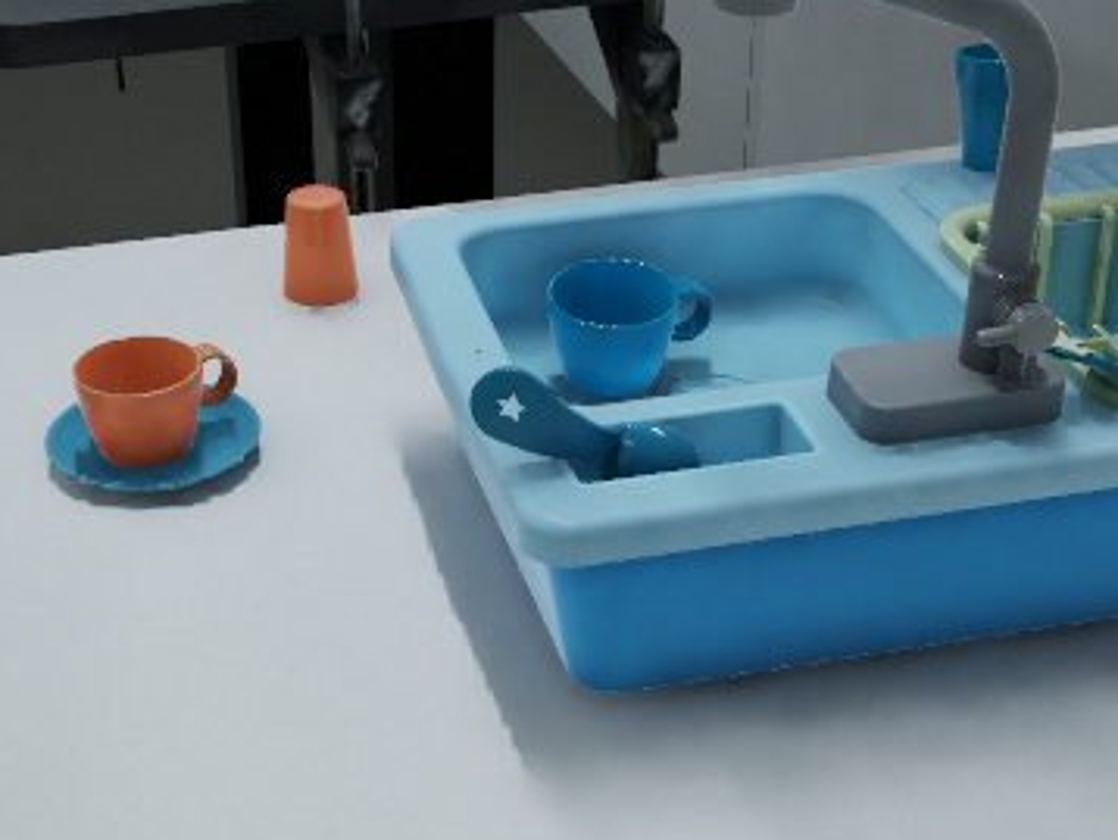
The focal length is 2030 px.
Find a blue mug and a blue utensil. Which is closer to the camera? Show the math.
Blue mug: pixel (616, 310), depth ≈ 92.9 cm
Blue utensil: pixel (554, 438), depth ≈ 73.8 cm
Compare the depths: 73.8 < 92.9
Answer: blue utensil
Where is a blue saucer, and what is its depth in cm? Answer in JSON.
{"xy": [82, 460], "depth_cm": 93.1}
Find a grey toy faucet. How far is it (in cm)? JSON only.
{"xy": [963, 373], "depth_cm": 77.0}
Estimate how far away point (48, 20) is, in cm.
110.3
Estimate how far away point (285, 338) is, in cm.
103.8
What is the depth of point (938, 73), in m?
2.034
